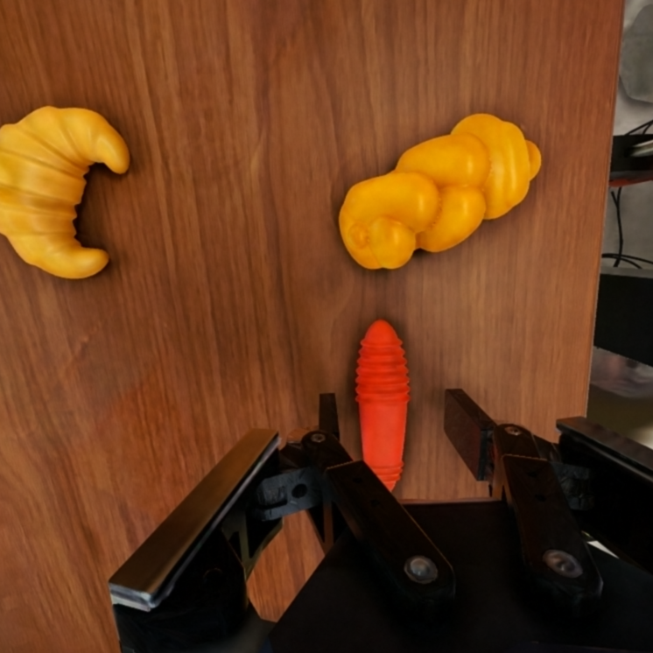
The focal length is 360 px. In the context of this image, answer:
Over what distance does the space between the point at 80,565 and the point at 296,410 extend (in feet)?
0.482

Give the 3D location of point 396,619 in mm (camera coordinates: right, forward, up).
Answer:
(12, 63, -51)

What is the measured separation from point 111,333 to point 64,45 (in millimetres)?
115

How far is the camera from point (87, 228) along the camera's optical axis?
155mm

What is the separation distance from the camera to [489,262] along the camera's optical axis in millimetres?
161

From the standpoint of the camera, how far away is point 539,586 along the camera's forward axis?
0.064 m

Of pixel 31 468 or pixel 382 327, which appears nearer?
pixel 382 327

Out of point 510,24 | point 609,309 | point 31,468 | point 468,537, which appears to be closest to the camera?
point 468,537

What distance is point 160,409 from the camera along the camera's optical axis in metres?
0.174

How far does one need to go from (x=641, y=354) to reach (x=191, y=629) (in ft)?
1.354

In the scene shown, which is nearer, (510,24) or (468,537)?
(468,537)

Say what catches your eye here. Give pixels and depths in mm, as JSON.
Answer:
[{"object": "toy croissant", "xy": [19, 202], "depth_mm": 132}, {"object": "spoon", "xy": [383, 363], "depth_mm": 157}, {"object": "toy bread", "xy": [403, 210], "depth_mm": 130}]

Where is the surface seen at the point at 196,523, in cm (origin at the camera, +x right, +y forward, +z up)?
(-2.8, 7.8, -4.3)

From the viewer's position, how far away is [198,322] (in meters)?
0.165

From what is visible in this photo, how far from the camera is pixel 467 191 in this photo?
0.130 meters

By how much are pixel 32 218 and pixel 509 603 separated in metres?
0.183

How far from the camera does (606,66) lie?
144 mm

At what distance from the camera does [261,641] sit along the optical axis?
66 millimetres
